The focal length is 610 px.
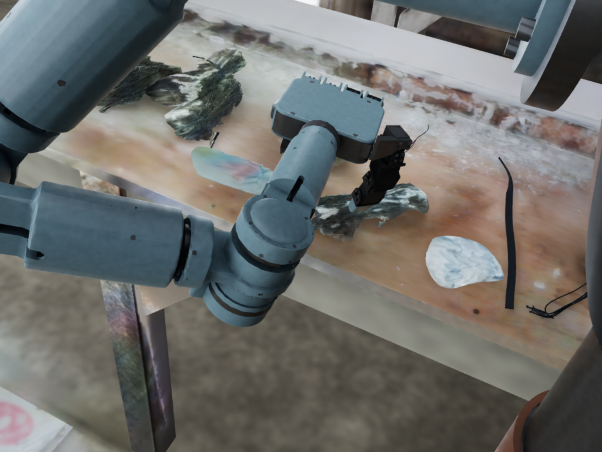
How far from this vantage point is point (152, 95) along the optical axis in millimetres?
968

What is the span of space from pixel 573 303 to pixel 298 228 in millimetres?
428

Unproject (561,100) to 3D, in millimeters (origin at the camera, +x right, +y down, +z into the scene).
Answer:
(118, -57, 275)

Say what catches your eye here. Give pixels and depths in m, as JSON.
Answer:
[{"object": "blue white scrap", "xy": [457, 269], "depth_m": 0.732}, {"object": "black strip", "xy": [510, 297], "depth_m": 0.733}, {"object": "tied black strands", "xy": [559, 310], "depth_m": 0.723}]

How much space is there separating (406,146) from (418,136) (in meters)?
0.375

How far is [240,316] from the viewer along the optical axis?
0.517 m

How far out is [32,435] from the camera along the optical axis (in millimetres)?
1336

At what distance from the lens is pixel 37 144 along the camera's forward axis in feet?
1.445

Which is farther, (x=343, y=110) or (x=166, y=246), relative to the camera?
(x=343, y=110)

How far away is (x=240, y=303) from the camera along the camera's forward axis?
0.509 m

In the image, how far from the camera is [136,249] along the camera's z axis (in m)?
0.446

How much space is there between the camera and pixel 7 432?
4.367 ft

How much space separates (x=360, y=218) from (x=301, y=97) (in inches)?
8.50

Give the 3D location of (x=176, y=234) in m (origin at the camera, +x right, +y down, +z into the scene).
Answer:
(-0.095, 0.006, 0.459)

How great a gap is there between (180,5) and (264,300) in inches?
9.52

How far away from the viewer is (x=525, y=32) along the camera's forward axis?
265 mm

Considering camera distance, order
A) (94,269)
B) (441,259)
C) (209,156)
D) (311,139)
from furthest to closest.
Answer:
(209,156)
(441,259)
(311,139)
(94,269)

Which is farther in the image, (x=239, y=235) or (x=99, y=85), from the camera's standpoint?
(x=239, y=235)
